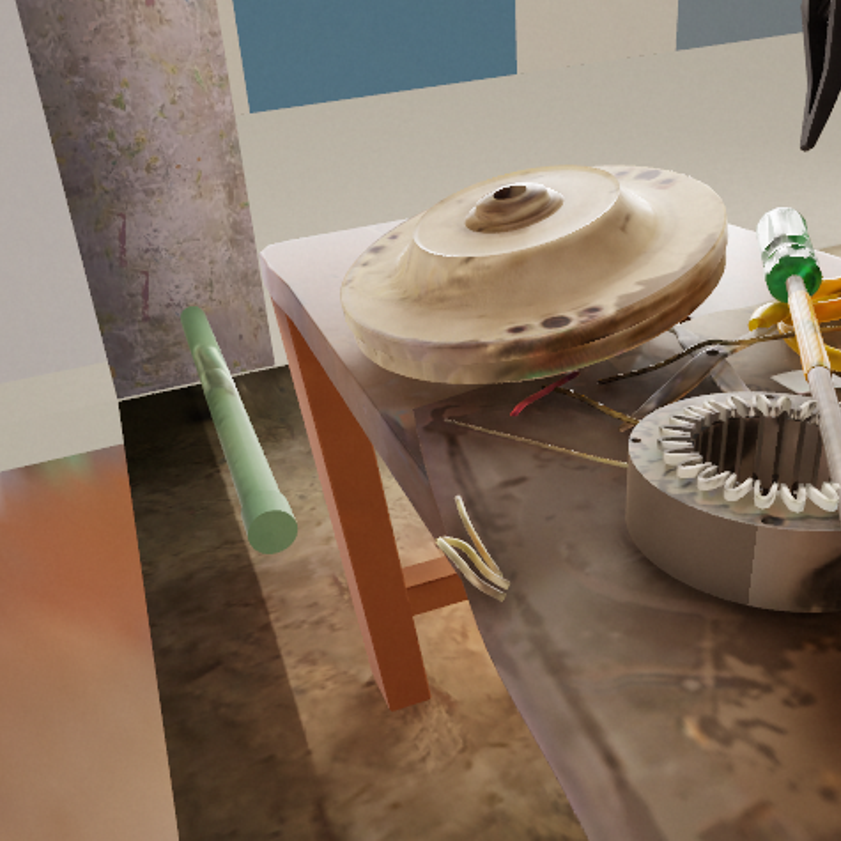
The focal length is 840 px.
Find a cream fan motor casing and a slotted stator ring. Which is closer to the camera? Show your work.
Cream fan motor casing: at (583, 232), depth ~ 39.7 cm
Slotted stator ring: at (726, 438), depth ~ 30.6 cm
Depths: 30.6 < 39.7
Answer: slotted stator ring
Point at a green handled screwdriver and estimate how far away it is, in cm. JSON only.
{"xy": [785, 254], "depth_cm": 41.8}
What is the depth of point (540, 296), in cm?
39.4
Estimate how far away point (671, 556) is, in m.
0.272
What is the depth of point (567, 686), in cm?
23.9
